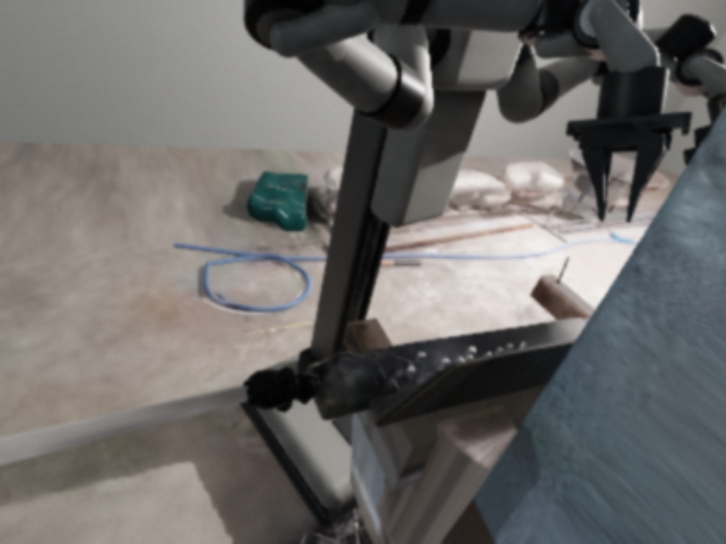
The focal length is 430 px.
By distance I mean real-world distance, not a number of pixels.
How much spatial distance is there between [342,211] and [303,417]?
0.617m

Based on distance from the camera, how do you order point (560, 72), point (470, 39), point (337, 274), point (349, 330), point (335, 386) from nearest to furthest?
point (335, 386) < point (349, 330) < point (470, 39) < point (560, 72) < point (337, 274)

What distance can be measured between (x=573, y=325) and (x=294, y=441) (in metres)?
0.911

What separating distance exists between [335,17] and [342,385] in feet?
1.109

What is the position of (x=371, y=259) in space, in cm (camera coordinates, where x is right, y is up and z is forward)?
(1.9, 3.1, 108.5)

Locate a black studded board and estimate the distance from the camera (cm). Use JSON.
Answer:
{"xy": [468, 366], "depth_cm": 33.1}

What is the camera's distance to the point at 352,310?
3.906ft

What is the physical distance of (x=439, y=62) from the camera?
68.5 cm

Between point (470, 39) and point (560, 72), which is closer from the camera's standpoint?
point (470, 39)

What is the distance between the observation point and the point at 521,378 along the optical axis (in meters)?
0.381

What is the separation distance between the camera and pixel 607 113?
1.438 feet

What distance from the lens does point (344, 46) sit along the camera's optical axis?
492 millimetres

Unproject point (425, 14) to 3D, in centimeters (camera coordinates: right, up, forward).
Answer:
(6.2, 25.6, 43.1)

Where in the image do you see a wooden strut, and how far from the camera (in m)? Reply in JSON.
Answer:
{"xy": [558, 301], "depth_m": 0.728}

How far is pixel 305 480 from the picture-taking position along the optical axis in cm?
118.1

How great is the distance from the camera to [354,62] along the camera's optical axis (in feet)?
1.685

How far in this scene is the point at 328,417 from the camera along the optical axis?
329 mm

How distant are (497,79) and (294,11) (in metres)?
0.478

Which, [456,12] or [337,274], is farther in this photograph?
[337,274]
